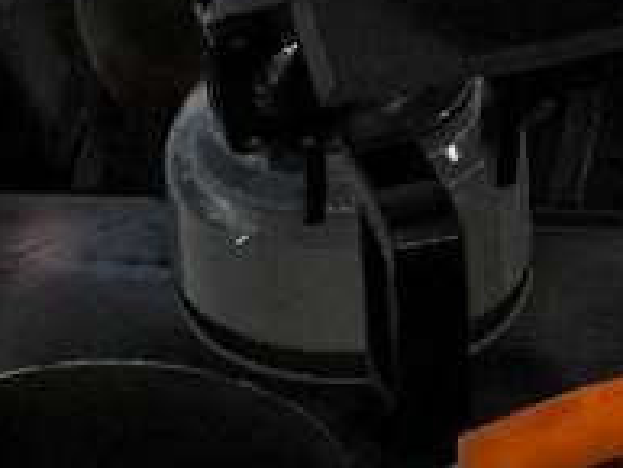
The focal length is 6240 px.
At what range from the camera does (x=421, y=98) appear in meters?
2.17

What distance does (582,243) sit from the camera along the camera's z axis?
2258 mm

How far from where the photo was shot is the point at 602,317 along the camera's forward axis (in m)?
2.22

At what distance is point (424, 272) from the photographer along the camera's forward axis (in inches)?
82.76

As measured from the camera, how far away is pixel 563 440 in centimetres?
191.5

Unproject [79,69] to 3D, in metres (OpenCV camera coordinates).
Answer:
(-0.093, -0.066, 2.494)

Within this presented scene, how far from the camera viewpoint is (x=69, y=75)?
8.147 feet

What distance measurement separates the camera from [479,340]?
2210 mm

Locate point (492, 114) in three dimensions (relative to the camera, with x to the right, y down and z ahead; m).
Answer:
(0.061, -0.040, 2.100)

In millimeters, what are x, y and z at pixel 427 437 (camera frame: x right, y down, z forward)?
(40, 70, 2162)

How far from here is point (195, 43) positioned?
7.493 feet

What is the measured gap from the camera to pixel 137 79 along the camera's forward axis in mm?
2314
